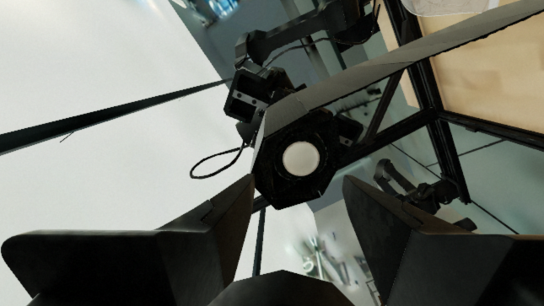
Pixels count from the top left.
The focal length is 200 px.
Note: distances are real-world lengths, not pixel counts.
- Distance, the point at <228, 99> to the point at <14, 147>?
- 182.8 centimetres
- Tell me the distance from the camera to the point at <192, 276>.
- 4.9 centimetres
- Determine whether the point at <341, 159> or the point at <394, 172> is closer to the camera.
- the point at <341, 159>
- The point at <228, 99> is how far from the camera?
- 26.5 centimetres
